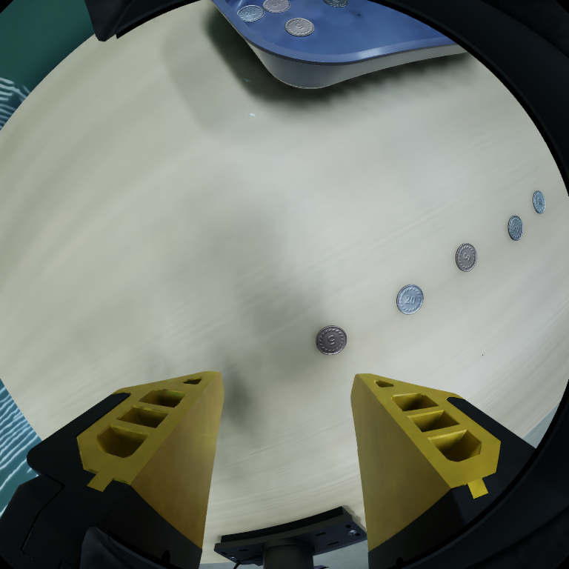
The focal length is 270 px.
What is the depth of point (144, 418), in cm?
6.0
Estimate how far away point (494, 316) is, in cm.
20.4
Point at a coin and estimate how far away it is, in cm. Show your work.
Position in the image: (327, 336)
Edge pixels: (315, 340), (346, 340)
Span in the image = 346 - 315 = 31 px
True span ~ 2.4 cm
Distance = focal length * true span / span in the image = 270 * 2.4 / 31 = 20.9 cm
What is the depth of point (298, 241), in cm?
18.9
